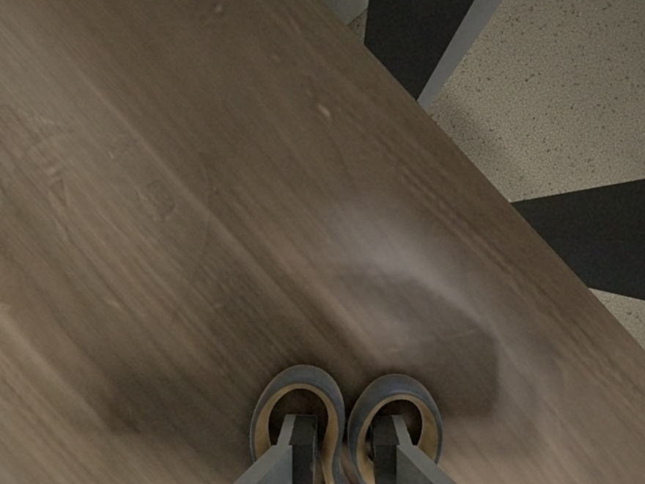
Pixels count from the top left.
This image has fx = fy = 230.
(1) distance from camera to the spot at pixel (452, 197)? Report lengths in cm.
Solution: The spot at pixel (452, 197) sits about 10.3 centimeters away.
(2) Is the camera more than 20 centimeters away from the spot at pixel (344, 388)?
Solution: no
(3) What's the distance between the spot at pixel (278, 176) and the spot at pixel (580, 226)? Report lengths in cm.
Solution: I get 53.4 centimeters.
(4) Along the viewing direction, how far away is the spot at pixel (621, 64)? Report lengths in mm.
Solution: Approximately 821 millimeters.
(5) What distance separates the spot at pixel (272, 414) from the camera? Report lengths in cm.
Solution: It's about 11.6 centimeters away.
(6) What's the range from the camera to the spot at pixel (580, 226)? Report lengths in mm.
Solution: Estimated at 364 millimeters.
